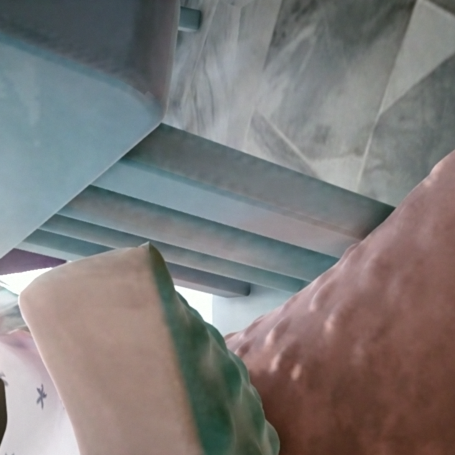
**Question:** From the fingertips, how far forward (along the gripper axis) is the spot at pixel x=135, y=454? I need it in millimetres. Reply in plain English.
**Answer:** Moving straight along its axis, the tool tip reaches the level of the spot at pixel x=135, y=454 after 18 mm.

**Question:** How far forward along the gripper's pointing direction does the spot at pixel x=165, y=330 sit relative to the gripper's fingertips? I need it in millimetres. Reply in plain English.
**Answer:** Measured along the approach axis, the fingertips are short of the spot at pixel x=165, y=330 by 19 mm.

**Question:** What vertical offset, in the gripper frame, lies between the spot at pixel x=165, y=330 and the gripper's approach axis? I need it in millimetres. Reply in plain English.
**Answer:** From the hand camera's perspective, the spot at pixel x=165, y=330 is offset from the gripper centerline by 7 mm up.

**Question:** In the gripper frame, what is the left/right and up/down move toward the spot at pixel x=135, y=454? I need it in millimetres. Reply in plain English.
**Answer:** The planar move that aligns the end effector with the spot at pixel x=135, y=454 is 21 mm left and 23 mm down.

